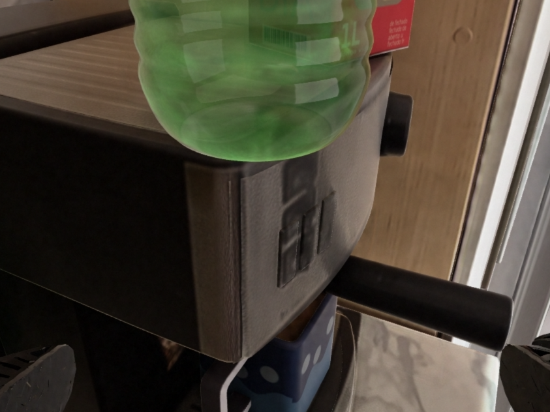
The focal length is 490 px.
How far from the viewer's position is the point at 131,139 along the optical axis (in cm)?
17.7

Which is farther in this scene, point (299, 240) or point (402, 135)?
point (402, 135)

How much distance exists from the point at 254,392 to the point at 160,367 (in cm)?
6.6

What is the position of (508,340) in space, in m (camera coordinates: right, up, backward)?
(0.530, -0.306, -1.127)

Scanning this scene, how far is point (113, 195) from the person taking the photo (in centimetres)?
19.3

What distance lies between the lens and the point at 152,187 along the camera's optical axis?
0.181m

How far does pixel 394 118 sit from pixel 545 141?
763 mm

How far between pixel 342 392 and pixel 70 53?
29.6 centimetres

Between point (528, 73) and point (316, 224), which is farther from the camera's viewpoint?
point (528, 73)

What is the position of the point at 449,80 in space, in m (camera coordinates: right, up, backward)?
(0.133, 0.096, -0.375)

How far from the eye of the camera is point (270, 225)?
19.0 cm

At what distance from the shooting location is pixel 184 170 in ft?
0.559

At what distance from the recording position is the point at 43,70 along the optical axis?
0.245 m

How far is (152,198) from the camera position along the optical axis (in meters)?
0.184

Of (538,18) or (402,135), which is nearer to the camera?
(402,135)

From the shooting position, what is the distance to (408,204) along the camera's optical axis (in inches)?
17.23

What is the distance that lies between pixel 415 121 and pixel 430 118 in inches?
0.47
